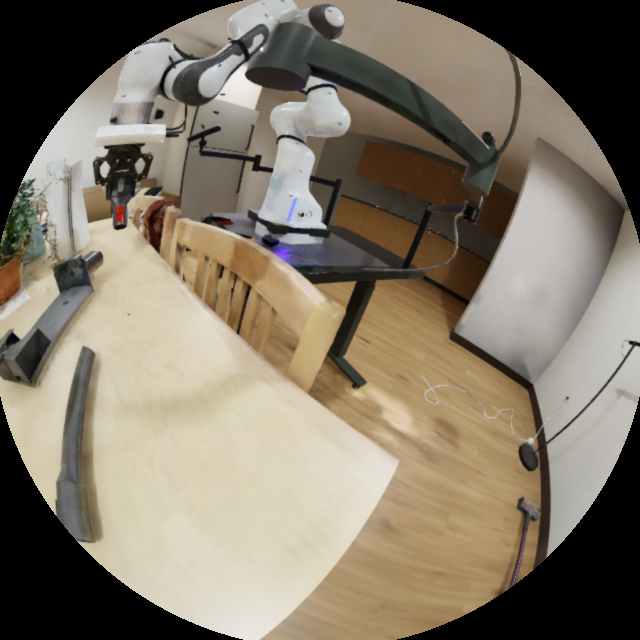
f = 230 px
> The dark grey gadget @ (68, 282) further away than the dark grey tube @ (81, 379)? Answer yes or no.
Yes.
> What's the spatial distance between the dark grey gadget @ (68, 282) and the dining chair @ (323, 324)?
51.8 cm.
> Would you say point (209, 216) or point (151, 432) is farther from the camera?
Point (209, 216).
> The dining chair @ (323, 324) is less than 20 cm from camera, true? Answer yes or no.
No.
